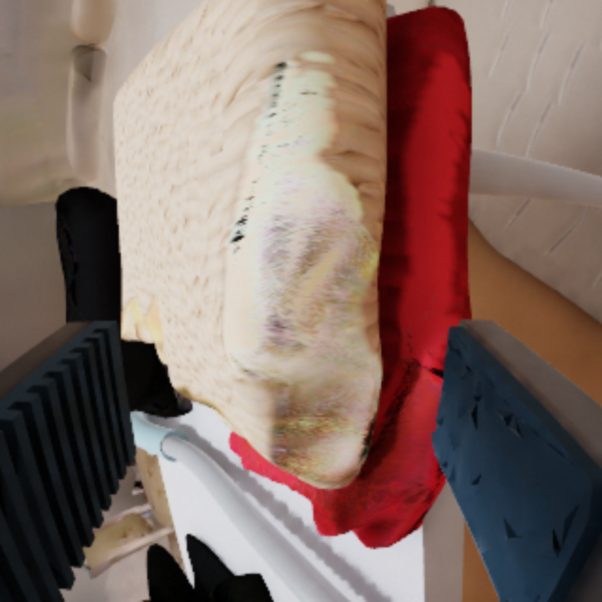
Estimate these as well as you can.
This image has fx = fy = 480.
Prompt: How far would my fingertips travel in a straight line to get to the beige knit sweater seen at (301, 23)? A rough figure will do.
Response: 4 inches

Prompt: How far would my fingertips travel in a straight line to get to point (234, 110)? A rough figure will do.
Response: 4 inches

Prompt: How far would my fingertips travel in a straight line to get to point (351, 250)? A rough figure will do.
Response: 3 inches

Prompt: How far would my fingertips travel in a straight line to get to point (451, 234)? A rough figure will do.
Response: 5 inches

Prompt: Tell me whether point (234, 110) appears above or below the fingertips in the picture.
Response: above

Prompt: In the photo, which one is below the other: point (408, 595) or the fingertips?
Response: point (408, 595)

